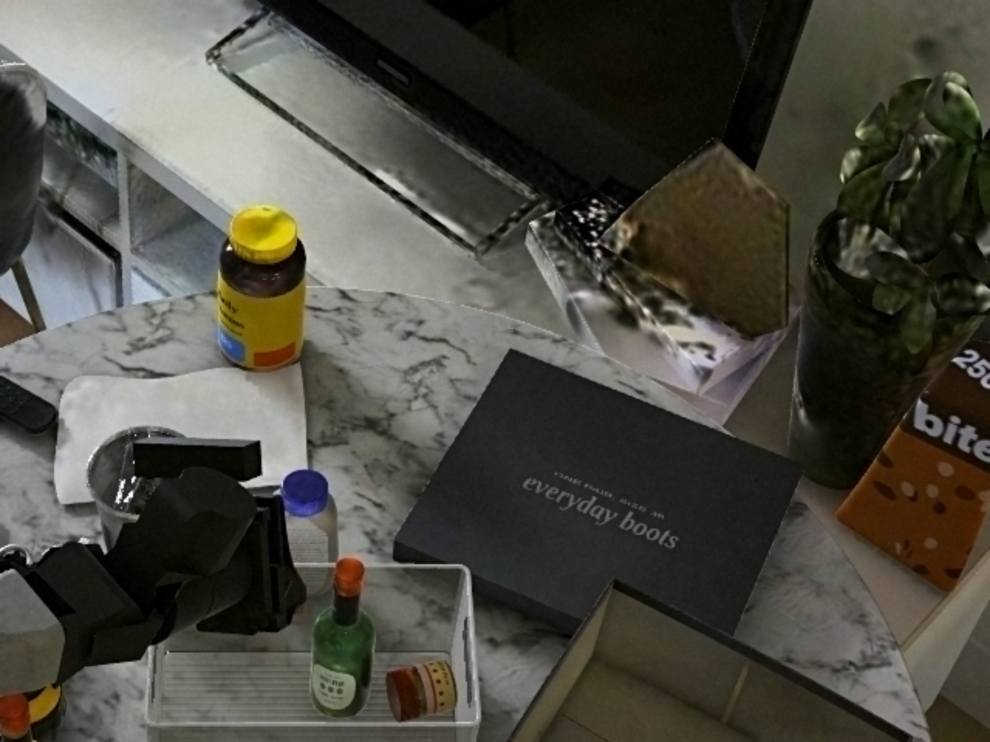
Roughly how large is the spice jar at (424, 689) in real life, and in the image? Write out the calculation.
True size: about 6.0 cm
Edges: (388, 698), (456, 682)
Apparent size = sqrt((456 - 388)^2 + (698 - 682)^2) = 70 px
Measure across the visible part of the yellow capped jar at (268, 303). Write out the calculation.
True size: about 8.1 cm
Edges: (218, 303), (304, 303)
Apparent size = 304 - 218 = 86 px
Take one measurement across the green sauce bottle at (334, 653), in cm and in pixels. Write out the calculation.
True size: about 5.1 cm
Edges: (311, 652), (373, 657)
Apparent size = sqrt((373 - 311)^2 + (657 - 652)^2) = 62 px
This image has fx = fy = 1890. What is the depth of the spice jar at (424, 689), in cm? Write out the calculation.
Depth = focal length * true size / apparent size = 1890 * 6.0 / 70 = 162.0 cm
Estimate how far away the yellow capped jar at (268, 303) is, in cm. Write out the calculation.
Depth = focal length * true size / apparent size = 1890 * 8.1 / 86 = 178.0 cm
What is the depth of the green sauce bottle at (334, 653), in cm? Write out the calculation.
Depth = focal length * true size / apparent size = 1890 * 5.1 / 62 = 155.5 cm
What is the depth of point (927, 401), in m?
1.704
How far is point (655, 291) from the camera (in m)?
2.056
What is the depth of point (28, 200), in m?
2.276
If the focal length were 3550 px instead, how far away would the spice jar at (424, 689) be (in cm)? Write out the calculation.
Depth = focal length * true size / apparent size = 3550 * 6.0 / 70 = 304.3 cm
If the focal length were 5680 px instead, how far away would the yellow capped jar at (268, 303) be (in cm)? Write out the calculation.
Depth = focal length * true size / apparent size = 5680 * 8.1 / 86 = 535.0 cm
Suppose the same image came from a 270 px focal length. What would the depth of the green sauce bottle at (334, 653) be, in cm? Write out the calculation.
Depth = focal length * true size / apparent size = 270 * 5.1 / 62 = 22.2 cm
